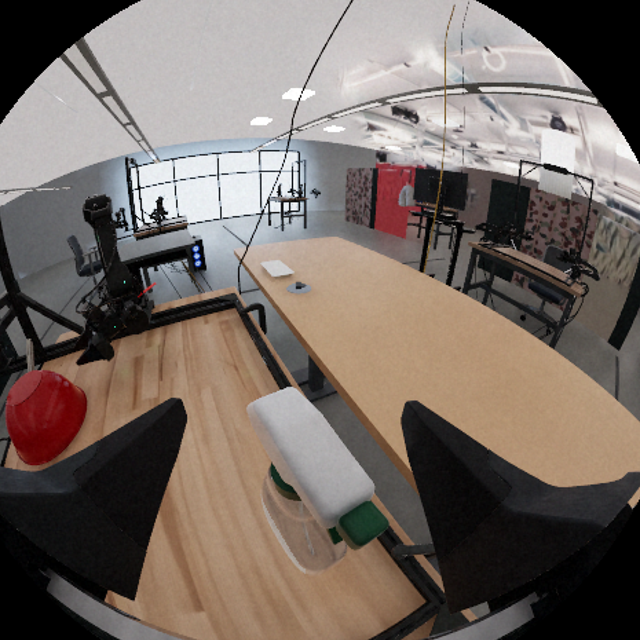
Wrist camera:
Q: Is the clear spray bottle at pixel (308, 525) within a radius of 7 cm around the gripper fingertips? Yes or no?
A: no
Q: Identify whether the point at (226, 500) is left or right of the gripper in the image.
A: left
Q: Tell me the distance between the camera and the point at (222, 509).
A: 29.2 cm
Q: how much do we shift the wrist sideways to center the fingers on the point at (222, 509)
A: 11.8 cm left
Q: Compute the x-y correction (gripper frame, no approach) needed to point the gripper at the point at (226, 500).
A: 11.4 cm left and 28.6 cm down
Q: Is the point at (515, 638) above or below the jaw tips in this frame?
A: below
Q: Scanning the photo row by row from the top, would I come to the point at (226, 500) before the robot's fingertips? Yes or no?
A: no
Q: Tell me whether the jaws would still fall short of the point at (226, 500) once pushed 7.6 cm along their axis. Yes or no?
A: yes
